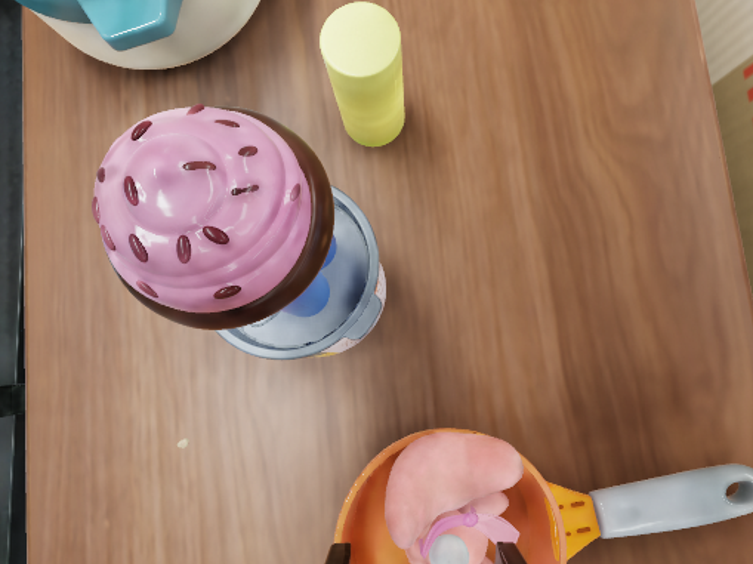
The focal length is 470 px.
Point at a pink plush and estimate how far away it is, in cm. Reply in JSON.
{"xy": [450, 471], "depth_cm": 16.6}
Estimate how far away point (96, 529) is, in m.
0.21
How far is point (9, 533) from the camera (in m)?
0.26
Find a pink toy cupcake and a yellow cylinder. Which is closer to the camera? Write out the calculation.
Pink toy cupcake: pixel (255, 187), depth ≈ 8.7 cm
Yellow cylinder: pixel (363, 86), depth ≈ 17.7 cm
Compare the depths: 8.7 < 17.7
Closer to the camera: pink toy cupcake
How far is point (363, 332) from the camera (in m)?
0.16
